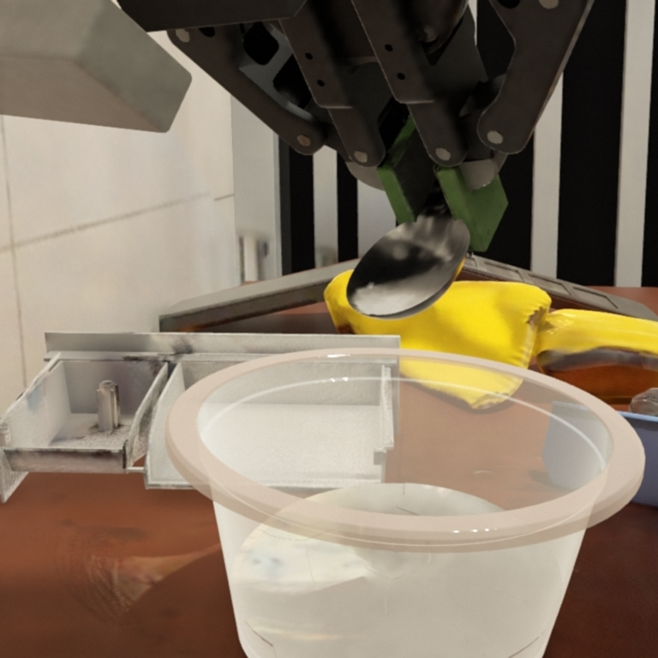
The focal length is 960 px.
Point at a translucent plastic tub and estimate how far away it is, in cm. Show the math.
Location: (319, 607)
Edge pixels: (213, 502), (628, 502)
Size in pixels = 628 − 213 = 415 px
Real size ≈ 10.7 cm
Depth = focal length × real size / size in pixels = 960 × 10.7 / 415 = 24.8 cm
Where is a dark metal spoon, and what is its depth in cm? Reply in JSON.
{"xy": [422, 272], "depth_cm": 30.3}
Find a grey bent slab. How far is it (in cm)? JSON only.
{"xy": [215, 311], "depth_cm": 75.7}
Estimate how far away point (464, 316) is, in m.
0.629
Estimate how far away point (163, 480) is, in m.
0.422
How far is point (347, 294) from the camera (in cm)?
29.7
